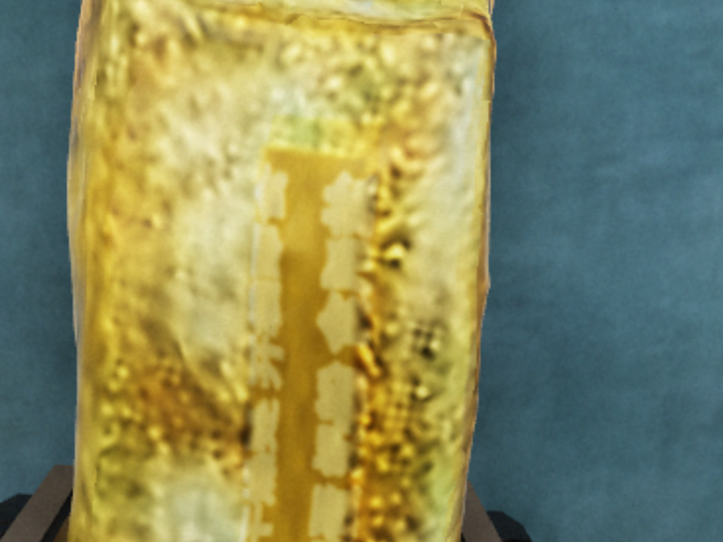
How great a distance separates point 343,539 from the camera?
0.374ft

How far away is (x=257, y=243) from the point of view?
0.111m

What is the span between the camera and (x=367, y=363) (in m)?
0.113

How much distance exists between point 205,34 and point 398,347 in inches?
1.71

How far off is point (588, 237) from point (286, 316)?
0.077 m

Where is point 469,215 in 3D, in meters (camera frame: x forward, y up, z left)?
(0.113, 0.007, -0.013)

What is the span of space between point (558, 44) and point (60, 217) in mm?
92

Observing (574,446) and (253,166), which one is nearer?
(253,166)

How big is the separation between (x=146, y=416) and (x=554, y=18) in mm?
100

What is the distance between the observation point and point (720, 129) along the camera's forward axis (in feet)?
0.553

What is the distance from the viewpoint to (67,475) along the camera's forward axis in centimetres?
14.0

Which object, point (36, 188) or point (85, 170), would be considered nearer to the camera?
point (85, 170)

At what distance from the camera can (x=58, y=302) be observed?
6.47 inches

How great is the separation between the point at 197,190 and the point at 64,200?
0.062 m

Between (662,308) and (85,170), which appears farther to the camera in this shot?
(662,308)

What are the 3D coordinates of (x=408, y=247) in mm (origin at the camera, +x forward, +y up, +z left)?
(112, 3, -6)

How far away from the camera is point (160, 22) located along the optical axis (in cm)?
10.7

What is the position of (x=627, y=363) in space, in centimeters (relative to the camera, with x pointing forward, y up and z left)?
(17.4, -1.7, -4.9)

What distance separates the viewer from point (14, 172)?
0.161 metres

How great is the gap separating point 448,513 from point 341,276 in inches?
1.29

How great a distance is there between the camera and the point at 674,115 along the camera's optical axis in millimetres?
168
